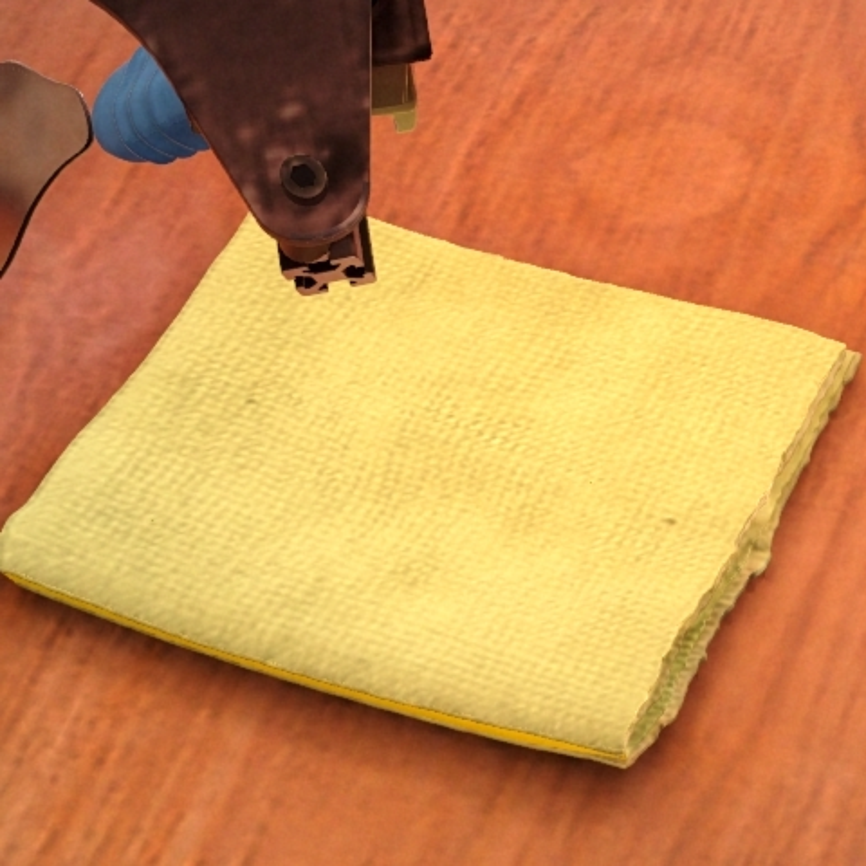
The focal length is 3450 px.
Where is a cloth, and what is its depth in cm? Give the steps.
Position in the image: (249, 507)
Opposite edges: (121, 388), (766, 567)
Size in pixels = √((766 - 121)² + (567 - 388)²) = 669 px
Actual size ≈ 11.1 cm
Distance from the camera = focal length · actual size / size in pixels = 3450 · 11.1 / 669 = 57.2 cm
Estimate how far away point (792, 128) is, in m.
0.634
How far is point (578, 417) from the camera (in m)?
0.565
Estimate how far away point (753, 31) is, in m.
0.656
